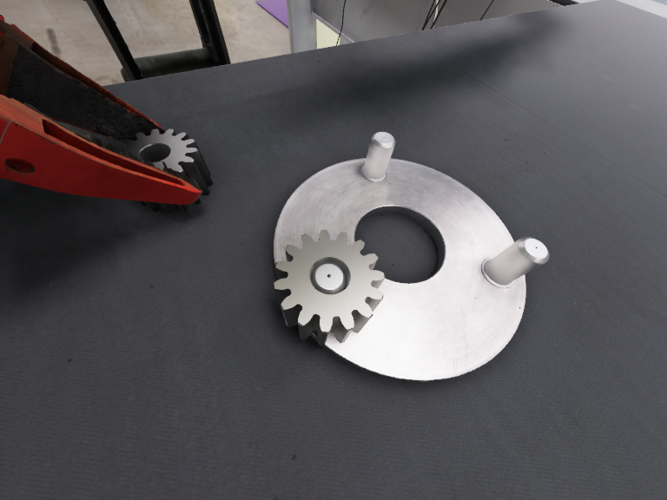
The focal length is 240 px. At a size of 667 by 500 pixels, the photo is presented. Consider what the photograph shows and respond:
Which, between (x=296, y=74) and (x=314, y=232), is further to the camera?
(x=296, y=74)

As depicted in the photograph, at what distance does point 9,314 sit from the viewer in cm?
10.7

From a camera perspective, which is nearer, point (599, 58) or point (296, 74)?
point (296, 74)

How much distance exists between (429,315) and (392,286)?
22 mm

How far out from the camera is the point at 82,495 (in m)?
0.082

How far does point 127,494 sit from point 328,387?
7.5cm

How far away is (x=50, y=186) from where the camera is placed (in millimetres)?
85

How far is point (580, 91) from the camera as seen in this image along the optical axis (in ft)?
0.880

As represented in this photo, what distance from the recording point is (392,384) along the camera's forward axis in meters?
0.107

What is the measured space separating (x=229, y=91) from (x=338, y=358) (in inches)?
9.00

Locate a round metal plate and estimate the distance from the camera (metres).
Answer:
[461,305], 0.119 metres

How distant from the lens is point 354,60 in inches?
10.22

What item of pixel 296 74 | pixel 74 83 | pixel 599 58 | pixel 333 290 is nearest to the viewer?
pixel 333 290

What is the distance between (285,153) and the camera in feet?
0.578

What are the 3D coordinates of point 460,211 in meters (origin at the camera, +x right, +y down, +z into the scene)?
(0.078, -0.024, 0.151)

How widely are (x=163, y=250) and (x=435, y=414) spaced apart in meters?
0.151

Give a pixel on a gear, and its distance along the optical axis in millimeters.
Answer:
(363, 287), 91 millimeters

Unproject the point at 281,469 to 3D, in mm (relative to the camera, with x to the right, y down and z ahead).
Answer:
(-19, 80, 89)

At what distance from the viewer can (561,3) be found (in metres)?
0.708
